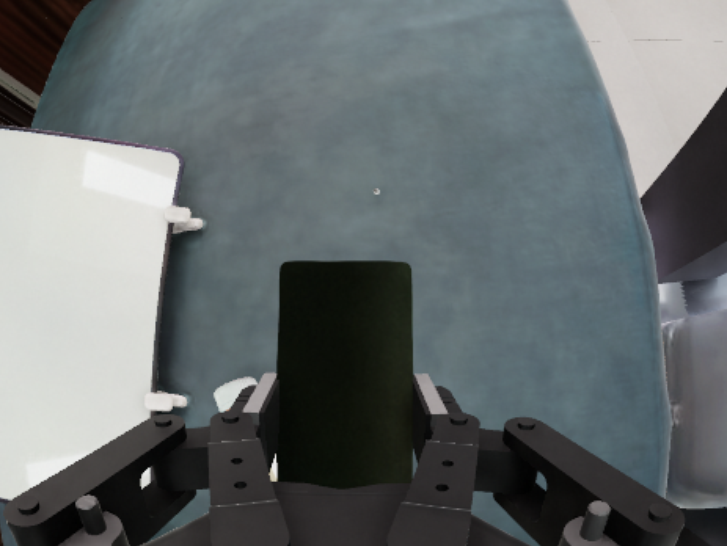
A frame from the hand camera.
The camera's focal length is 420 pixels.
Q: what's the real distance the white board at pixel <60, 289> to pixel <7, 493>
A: 168 millimetres.
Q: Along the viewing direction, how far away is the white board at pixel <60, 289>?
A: 254 millimetres.
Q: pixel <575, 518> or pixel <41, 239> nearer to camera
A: Pixel <575, 518>.
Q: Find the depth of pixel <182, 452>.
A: 97 millimetres.
